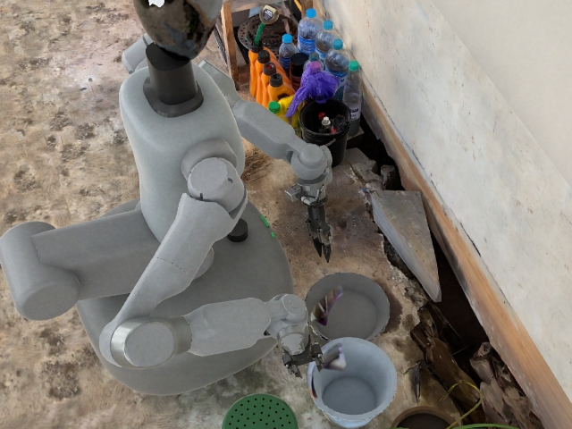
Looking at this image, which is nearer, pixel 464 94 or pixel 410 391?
pixel 464 94

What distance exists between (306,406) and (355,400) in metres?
0.131

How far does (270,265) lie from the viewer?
2.089 meters

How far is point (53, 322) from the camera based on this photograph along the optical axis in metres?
2.289

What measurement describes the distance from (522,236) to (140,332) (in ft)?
2.951

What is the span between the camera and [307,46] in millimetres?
2696

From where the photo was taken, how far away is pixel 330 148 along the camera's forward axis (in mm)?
2546

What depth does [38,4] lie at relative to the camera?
10.381 feet

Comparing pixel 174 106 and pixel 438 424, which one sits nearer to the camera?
pixel 174 106

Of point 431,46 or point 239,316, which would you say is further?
point 431,46

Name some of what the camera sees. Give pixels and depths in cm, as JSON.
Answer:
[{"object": "pale blue tub", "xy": [357, 381], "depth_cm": 216.8}, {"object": "grey wedge", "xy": [397, 209], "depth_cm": 232.5}]

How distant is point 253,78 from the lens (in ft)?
9.100

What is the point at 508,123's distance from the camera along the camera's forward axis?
1743 mm

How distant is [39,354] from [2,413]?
7.30 inches

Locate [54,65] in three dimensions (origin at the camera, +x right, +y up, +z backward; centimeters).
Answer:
(-84.5, 54.4, -294.6)

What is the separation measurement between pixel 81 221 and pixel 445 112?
1.177 meters

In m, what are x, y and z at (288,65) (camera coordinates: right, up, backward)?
(0.008, 0.509, -2.754)

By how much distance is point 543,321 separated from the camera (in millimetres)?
1843
